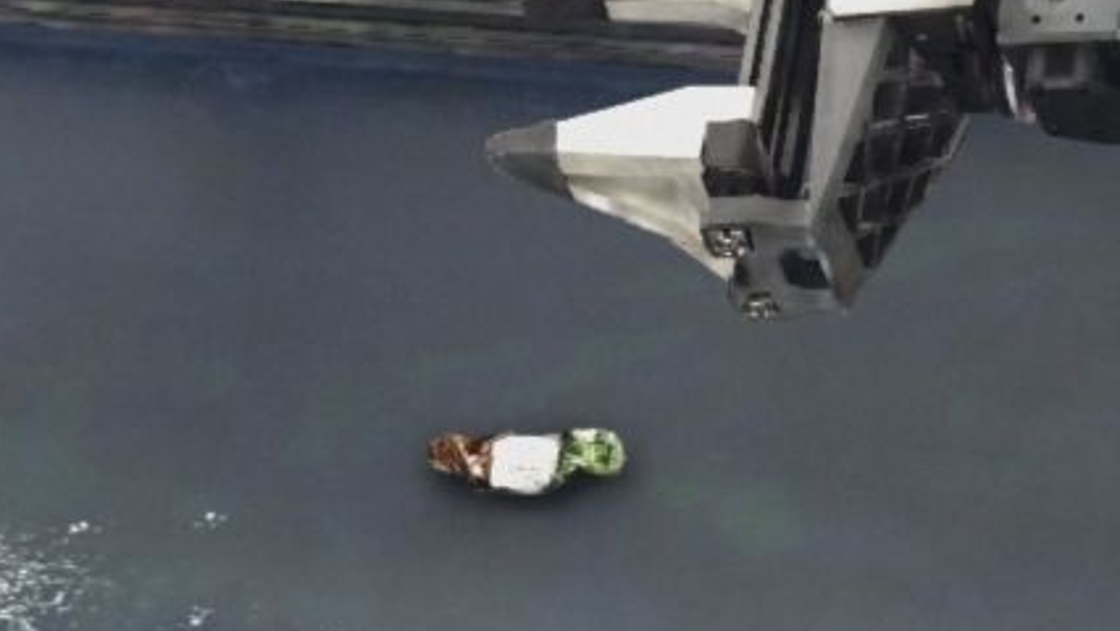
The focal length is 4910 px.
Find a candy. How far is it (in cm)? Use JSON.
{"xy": [527, 464], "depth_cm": 159.6}
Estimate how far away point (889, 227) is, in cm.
138.5
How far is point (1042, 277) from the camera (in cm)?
169.2
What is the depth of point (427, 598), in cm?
156.2
